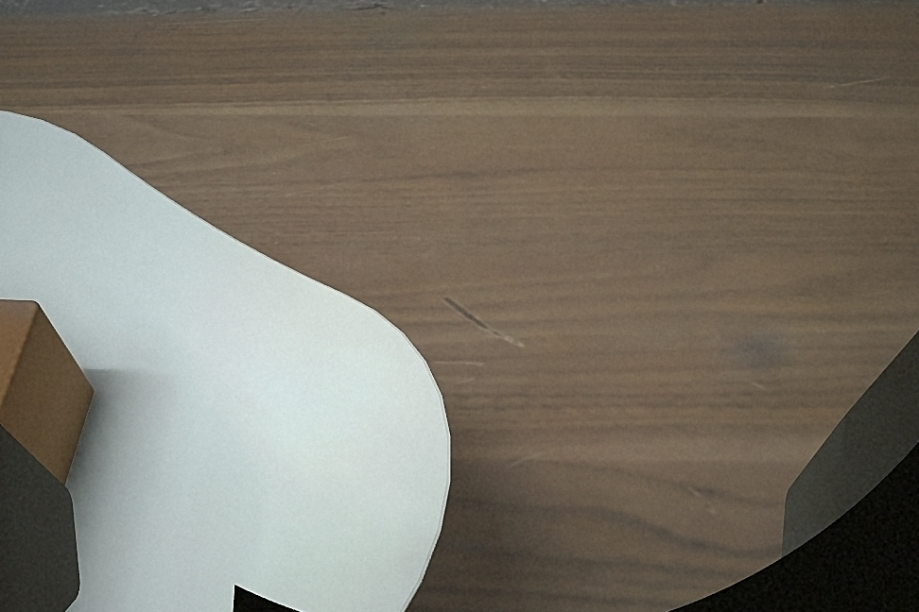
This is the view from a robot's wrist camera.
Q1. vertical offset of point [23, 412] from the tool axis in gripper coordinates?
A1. 0.8 in down.

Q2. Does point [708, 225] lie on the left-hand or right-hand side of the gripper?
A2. Right.

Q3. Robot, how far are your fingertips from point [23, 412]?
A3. 5.8 in.

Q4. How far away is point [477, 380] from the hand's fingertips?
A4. 10.4 in.

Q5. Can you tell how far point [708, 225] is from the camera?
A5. 16.1 in.

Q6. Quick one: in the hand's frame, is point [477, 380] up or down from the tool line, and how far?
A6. 2.1 in down.

